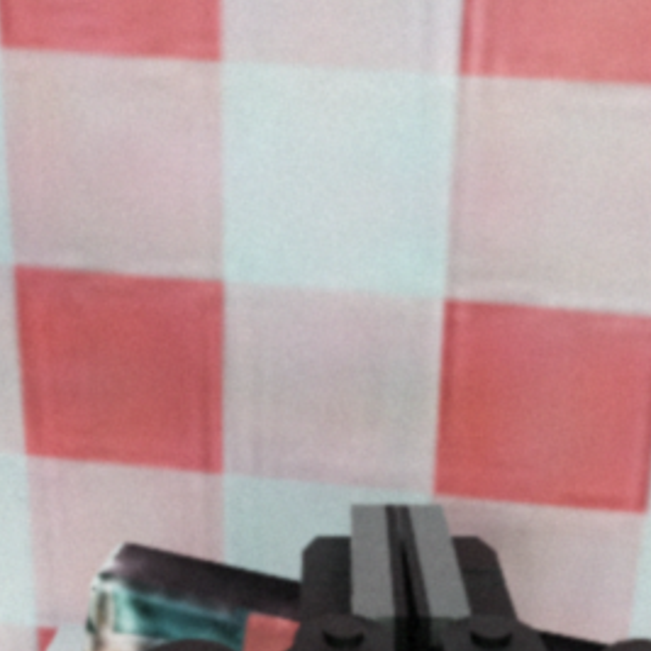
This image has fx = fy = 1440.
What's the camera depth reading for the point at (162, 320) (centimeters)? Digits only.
27.0
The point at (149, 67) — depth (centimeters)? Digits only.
25.2
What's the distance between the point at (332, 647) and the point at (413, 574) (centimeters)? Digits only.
2.3
